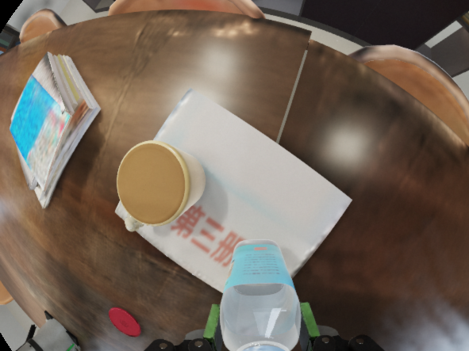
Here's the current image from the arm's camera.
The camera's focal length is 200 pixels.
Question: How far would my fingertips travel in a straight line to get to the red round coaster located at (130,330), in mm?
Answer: about 434 millimetres

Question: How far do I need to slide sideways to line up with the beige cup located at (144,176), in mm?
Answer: 118 millimetres to the left

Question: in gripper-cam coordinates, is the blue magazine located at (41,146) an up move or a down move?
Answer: up

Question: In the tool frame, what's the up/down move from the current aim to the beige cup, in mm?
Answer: 99 millimetres up

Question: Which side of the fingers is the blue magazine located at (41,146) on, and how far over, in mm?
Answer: 391 millimetres to the left

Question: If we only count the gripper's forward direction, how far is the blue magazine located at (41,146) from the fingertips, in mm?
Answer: about 99 millimetres

